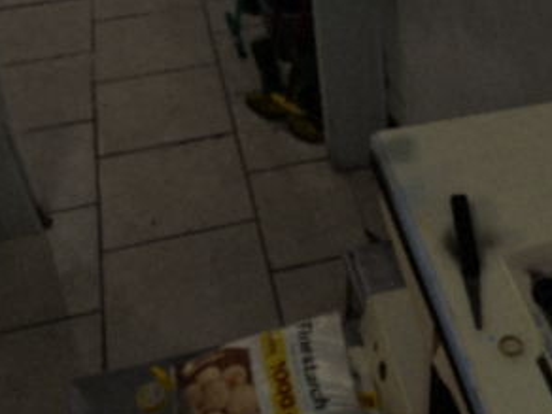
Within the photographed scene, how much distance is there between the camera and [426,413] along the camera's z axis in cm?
100.0

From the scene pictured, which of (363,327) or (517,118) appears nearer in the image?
(517,118)

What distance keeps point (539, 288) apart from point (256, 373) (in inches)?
19.53

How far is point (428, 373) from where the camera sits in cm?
94.5

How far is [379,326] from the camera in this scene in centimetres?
120.0

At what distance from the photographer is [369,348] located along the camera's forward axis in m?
1.233

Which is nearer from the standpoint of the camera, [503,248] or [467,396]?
[467,396]

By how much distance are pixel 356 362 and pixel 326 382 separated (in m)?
0.086

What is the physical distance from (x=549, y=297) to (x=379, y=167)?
30.2 cm

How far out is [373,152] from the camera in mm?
1041

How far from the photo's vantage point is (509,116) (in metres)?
1.041

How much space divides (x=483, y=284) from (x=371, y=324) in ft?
1.318

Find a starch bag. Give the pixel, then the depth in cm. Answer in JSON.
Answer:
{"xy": [242, 396], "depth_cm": 116.8}

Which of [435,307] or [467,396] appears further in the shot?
[435,307]

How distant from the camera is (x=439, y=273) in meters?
0.861

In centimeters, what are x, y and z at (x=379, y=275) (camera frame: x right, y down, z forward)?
(25.5, 17.0, 218.1)

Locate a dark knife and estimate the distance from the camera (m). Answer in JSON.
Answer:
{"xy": [467, 271], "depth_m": 0.854}

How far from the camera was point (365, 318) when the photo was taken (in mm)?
1253

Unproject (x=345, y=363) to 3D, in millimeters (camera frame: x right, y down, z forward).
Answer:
(92, 209, 1178)
